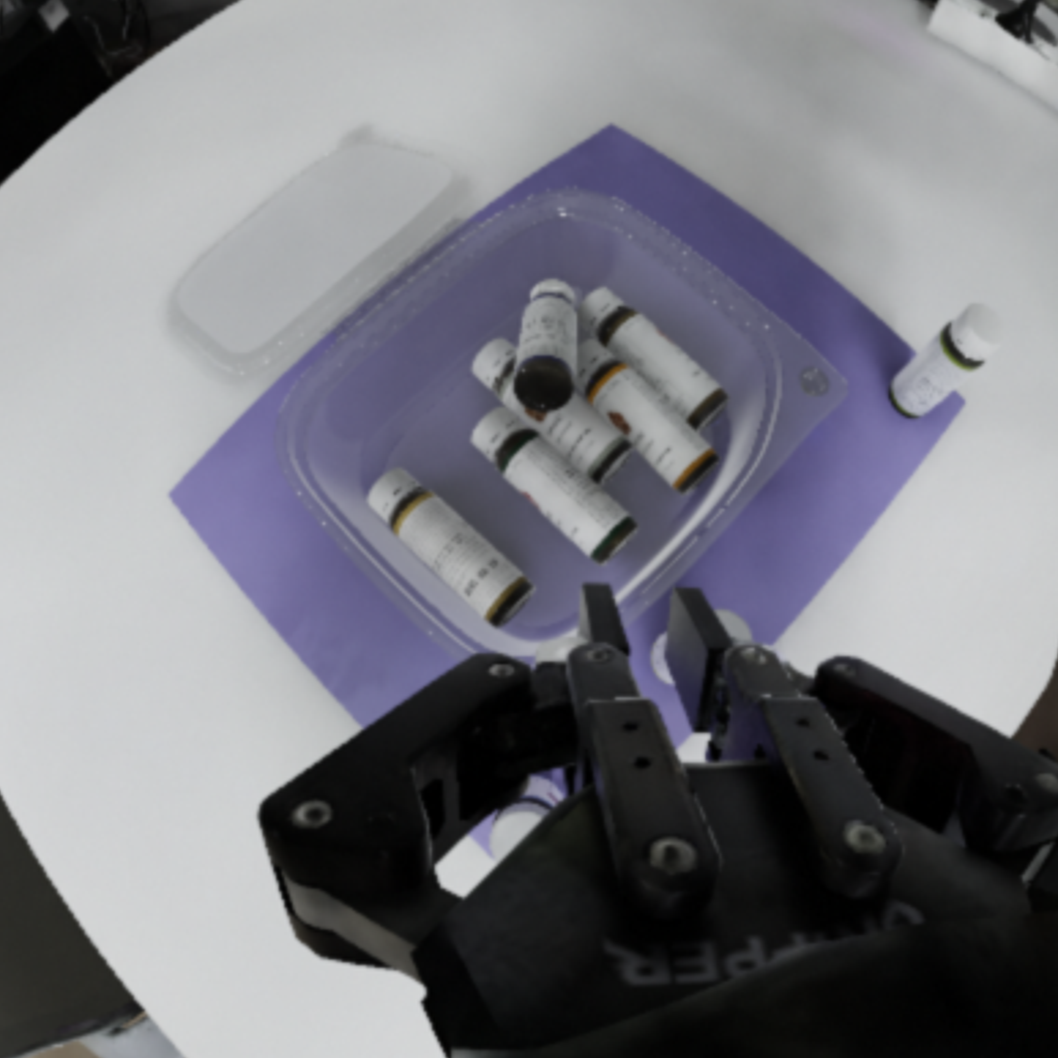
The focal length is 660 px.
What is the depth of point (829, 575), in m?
0.277
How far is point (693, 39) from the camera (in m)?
0.336
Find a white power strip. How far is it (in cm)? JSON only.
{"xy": [969, 36], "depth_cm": 32.2}
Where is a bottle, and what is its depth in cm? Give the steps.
Pixel: (690, 449)
Edges: (595, 371), (705, 481)
Apparent size = sqrt((705 - 595)**2 + (481 - 371)**2) = 156 px
True size ~ 6.6 cm
Distance = focal length * true size / apparent size = 660 * 6.6 / 156 = 27.9 cm
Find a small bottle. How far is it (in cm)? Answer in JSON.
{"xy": [632, 340], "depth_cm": 26.8}
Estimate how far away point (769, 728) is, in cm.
9.7
